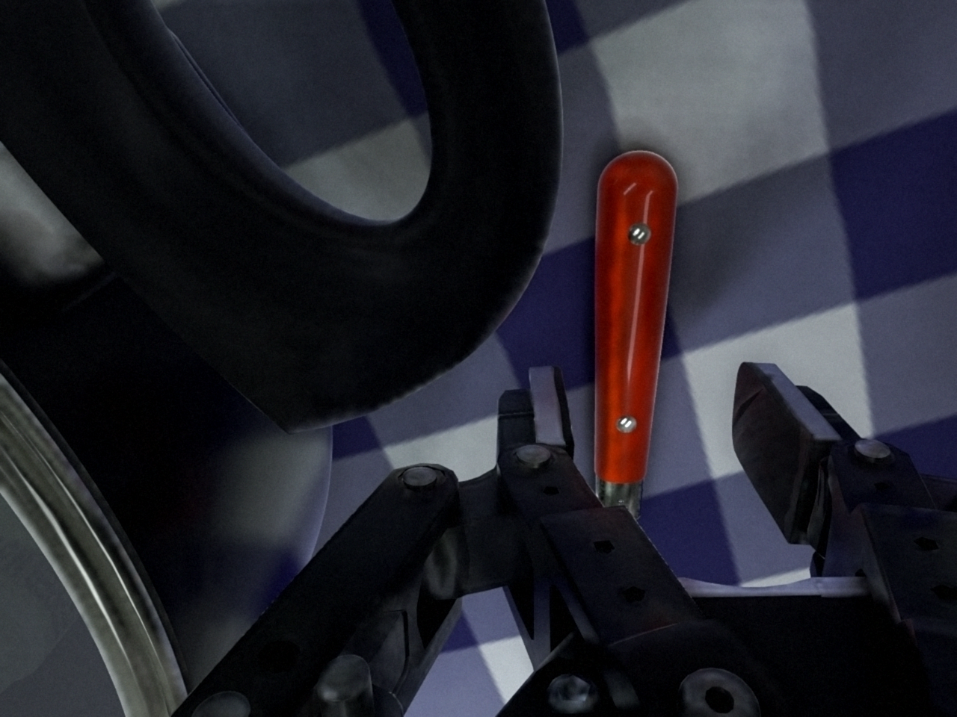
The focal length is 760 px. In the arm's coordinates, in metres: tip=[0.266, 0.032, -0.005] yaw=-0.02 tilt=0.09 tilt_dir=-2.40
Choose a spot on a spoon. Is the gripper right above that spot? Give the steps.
Spoon: at (645, 249)
Where the gripper would land: (635, 361)
Offset right in the picture ≈ 0.000 m
Offset up in the picture ≈ 0.029 m
Picture right, in the arm's axes = (cos(yaw), sin(yaw)) = (cos(-0.02), sin(-0.02)) = (1.000, -0.020)
Picture up, in the arm's axes = (-sin(yaw), cos(yaw)) = (0.020, 1.000)
Move = offset right × picture right + offset up × picture up = 0.000 × (1.000, -0.020) + 0.029 × (0.020, 1.000) = (0.001, 0.029) m
New position = tip + move = (0.266, 0.032) + (0.001, 0.029) = (0.267, 0.061) m
Length of the move = √(0.001² + 0.029²) = 0.029 m
Lined up (within 0.02 m)? 0.029 ≥ 0.02, so no
